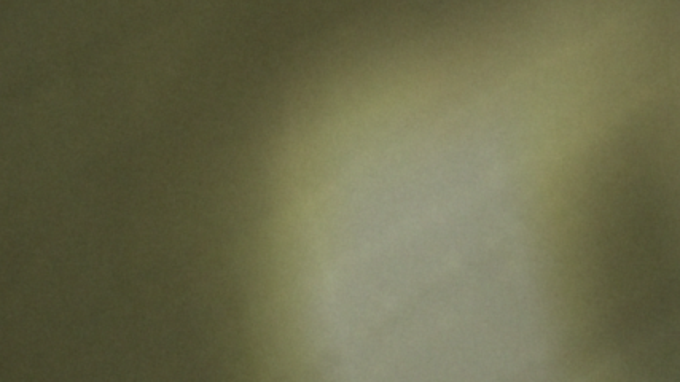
Prompt: What is the depth value of the spot at [524, 180]? (Unit: meters) Roughly is fine.
Response: Around 0.45 meters.

Prompt: Using depth, how far is the spot at [647, 70] from the spot at [513, 381]? (Unit: meters) Roughly is fine.
Response: Around 0.04 meters.

Prompt: Could you estimate how far the spot at [647, 70] is from the camera? (Unit: meters) Roughly is fine.
Response: Around 0.46 meters.

Prompt: What's the camera depth reading for the spot at [513, 381]? (Unit: meters) Roughly is fine.
Response: Around 0.46 meters.

Prompt: What's the camera depth reading for the spot at [96, 231]? (Unit: meters) Roughly is fine.
Response: Around 0.42 meters.

